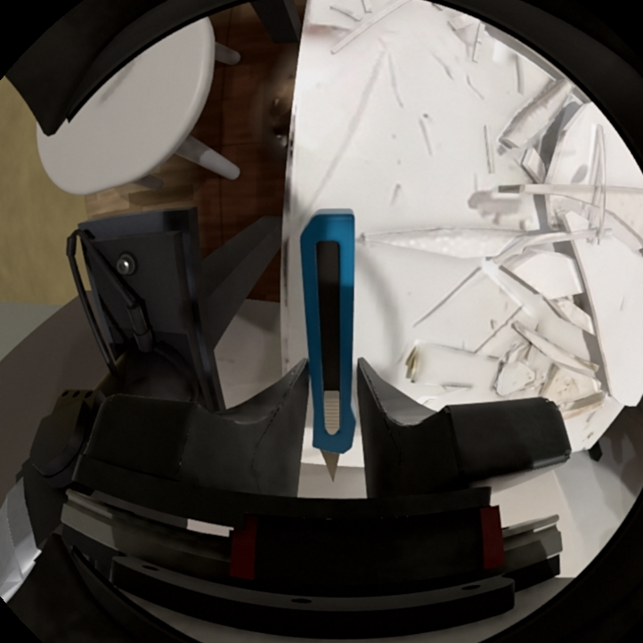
Relative to the end effector, the white scrap falls on the right.
Relative to the end effector, the large white offcut at [628, 313] falls on the right.
Relative to the end effector, the white offcut at [546, 274] falls on the right.
The approach-axis offset between the TCP and the white offcut at [546, 274] is 40 millimetres.
